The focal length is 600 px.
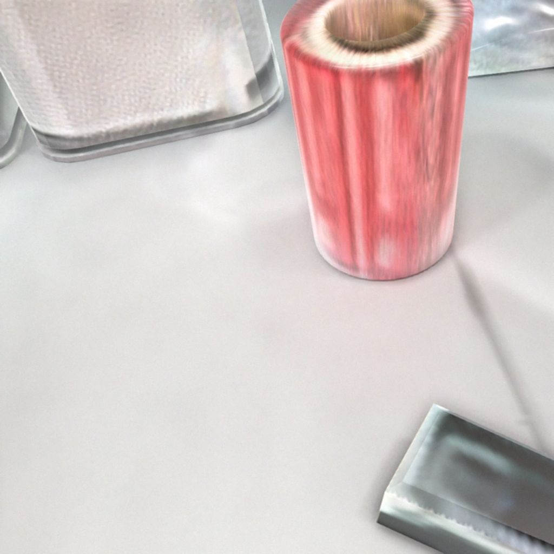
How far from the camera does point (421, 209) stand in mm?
182

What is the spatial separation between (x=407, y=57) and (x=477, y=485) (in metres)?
0.101

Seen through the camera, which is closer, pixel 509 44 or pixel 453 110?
pixel 453 110

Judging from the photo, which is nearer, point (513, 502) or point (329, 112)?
point (513, 502)

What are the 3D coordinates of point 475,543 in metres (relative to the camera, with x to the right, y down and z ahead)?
(0.046, 0.061, 0.137)

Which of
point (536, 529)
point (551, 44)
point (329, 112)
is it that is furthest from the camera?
point (551, 44)

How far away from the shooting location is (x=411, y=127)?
15.7 centimetres

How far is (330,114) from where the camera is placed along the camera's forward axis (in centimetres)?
15.8

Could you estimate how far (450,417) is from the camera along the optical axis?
14.6cm

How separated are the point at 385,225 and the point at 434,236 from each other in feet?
0.070

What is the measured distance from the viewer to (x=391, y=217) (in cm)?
18.2

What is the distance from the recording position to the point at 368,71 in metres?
0.144

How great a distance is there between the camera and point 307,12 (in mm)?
163

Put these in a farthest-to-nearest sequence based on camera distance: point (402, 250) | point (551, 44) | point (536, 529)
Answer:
1. point (551, 44)
2. point (402, 250)
3. point (536, 529)

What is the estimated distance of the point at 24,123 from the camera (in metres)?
0.303

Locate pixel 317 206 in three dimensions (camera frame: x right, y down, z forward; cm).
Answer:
(1.3, -2.3, 19.4)

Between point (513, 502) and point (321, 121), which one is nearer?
point (513, 502)

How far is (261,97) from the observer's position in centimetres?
27.2

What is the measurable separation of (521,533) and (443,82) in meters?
0.107

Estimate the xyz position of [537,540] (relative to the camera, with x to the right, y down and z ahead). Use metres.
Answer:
(0.055, 0.056, 0.127)

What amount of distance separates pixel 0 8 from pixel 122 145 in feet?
0.238
